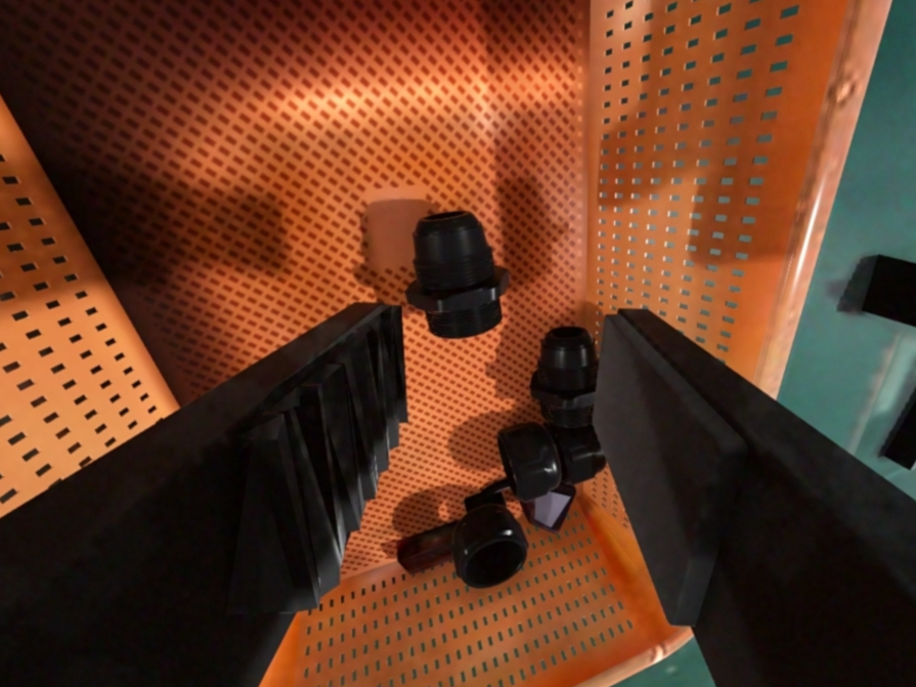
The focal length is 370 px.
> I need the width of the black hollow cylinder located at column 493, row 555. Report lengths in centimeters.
4.1 cm
